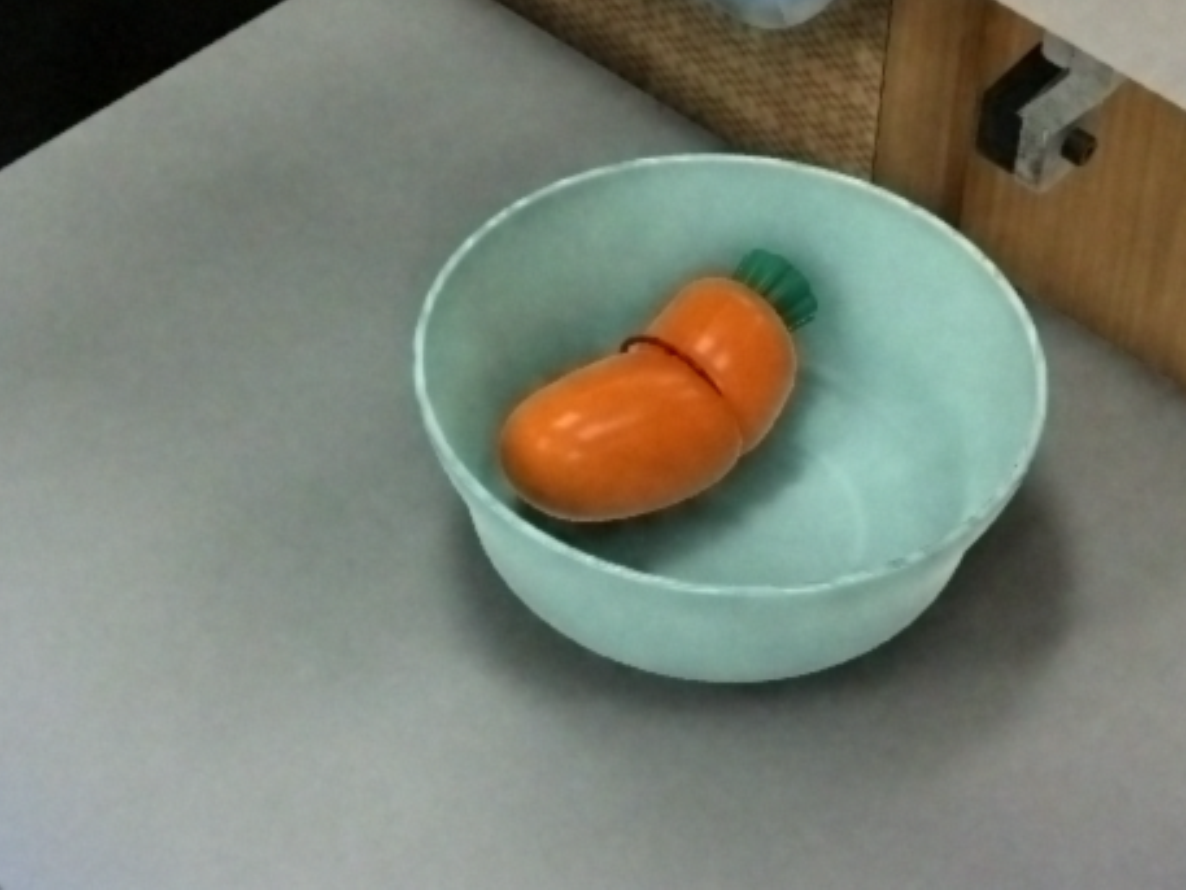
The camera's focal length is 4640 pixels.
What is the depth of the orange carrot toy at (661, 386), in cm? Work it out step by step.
Actual size: about 3.5 cm
Edges: (628, 339), (723, 475)
Apparent size = sqrt((723 - 628)^2 + (475 - 339)^2) = 166 px
Distance from the camera = focal length * actual size / apparent size = 4640 * 3.5 / 166 = 97.8 cm
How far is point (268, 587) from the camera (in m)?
0.96
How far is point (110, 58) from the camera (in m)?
1.33
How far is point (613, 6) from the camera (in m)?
1.06
